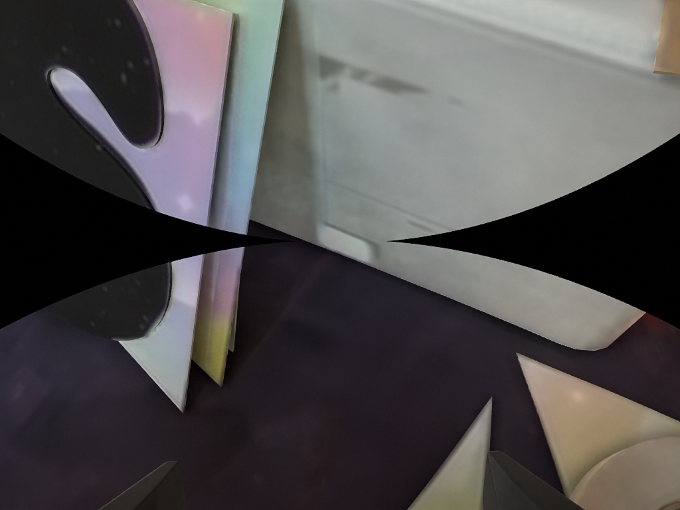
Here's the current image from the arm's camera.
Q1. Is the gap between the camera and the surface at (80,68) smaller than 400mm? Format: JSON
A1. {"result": true}

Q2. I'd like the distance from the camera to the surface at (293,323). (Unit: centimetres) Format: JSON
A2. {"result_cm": 33.7}

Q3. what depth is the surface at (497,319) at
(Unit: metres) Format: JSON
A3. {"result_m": 0.336}

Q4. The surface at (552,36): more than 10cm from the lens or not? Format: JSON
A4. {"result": true}

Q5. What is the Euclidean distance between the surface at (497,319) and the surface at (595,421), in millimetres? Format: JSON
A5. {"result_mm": 73}

